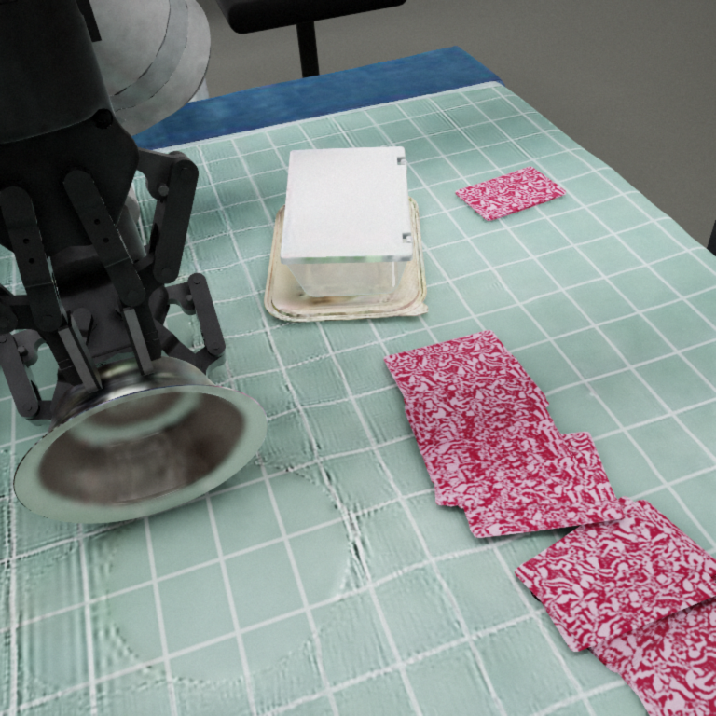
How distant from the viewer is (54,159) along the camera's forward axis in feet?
1.042

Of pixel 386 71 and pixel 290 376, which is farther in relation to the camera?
pixel 386 71

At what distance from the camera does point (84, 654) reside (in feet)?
1.304

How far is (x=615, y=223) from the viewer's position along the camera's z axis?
2.128ft

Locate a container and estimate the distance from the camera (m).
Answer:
(345, 215), 0.580 m

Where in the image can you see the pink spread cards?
(586, 485)

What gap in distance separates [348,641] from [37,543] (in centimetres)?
20.2

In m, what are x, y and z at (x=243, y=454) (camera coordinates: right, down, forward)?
(-0.068, 0.058, 0.446)

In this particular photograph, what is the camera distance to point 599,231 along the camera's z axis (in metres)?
0.643

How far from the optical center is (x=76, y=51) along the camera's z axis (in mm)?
294

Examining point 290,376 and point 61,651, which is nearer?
point 61,651

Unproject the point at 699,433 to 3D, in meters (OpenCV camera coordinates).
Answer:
(0.220, 0.049, 0.478)

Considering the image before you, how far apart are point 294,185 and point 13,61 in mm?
345

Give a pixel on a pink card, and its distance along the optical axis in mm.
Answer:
[526, 188], 694 mm

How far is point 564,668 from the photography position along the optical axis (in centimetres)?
37.1

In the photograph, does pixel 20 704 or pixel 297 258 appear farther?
pixel 297 258

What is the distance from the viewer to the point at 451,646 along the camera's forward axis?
0.387 m

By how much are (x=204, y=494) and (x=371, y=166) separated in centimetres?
31.0

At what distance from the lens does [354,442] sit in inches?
19.38

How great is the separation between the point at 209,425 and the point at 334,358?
131 mm
